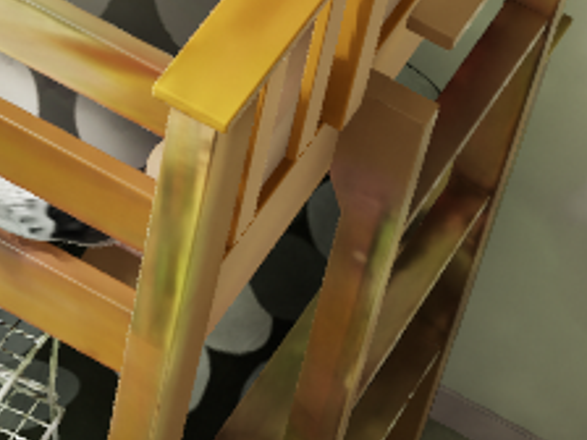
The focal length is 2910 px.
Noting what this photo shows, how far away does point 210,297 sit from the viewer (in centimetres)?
240.5

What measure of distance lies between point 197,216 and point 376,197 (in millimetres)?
444

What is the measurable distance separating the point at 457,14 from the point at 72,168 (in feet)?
1.32

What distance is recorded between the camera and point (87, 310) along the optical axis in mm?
2422

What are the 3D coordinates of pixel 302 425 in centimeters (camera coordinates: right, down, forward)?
(0.9, 20.8, 294.9)

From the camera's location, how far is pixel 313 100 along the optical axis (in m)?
2.46

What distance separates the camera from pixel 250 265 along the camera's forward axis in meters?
2.55

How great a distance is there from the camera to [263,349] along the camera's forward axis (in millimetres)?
3205

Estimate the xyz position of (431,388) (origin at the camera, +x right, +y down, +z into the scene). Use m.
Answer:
(0.163, 0.200, 3.442)

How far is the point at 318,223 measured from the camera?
11.000 feet

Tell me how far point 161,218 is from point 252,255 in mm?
301

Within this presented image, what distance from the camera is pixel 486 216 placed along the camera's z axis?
10.411ft

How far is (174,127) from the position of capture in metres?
2.16

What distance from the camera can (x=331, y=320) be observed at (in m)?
2.80

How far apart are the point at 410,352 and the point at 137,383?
0.97 metres

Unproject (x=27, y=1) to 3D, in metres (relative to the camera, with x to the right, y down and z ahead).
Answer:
(-0.200, -0.164, 2.177)

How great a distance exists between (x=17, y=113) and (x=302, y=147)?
12.26 inches

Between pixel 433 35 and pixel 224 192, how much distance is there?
0.33 m
